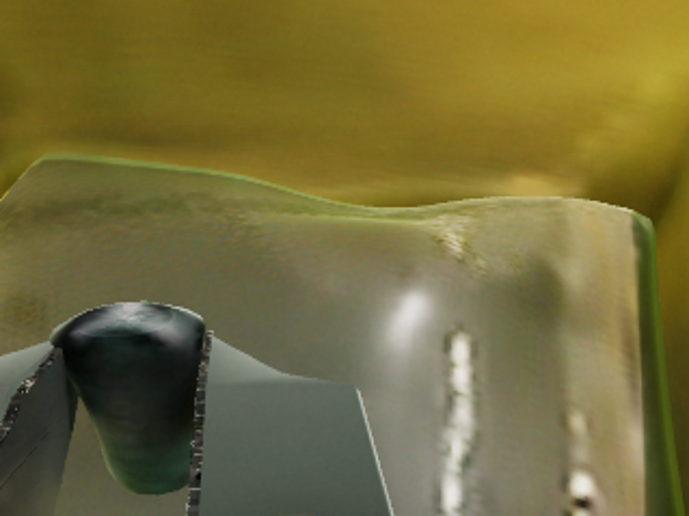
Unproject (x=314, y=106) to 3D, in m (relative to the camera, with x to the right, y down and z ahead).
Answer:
(-0.005, -0.026, 0.217)

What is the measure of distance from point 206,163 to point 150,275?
0.05 m

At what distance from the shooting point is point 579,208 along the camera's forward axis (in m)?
0.20

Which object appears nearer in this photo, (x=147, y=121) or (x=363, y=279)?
(x=363, y=279)

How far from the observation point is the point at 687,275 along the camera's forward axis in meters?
0.20

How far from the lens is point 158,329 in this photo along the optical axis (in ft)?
0.36

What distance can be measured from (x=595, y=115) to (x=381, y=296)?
0.06 m

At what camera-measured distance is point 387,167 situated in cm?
22.5

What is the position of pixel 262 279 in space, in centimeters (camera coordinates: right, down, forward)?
(-1.2, 0.3, 17.4)

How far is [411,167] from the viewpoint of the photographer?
224 mm

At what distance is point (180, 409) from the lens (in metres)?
0.12

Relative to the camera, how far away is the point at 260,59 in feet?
0.69

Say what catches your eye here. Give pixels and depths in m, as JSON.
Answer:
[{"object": "small dark cylinder", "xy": [117, 385], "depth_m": 0.112}]

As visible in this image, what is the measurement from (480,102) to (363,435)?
0.14 meters

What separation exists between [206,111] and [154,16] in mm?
21

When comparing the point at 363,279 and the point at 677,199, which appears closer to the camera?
the point at 363,279

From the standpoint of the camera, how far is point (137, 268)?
0.612ft
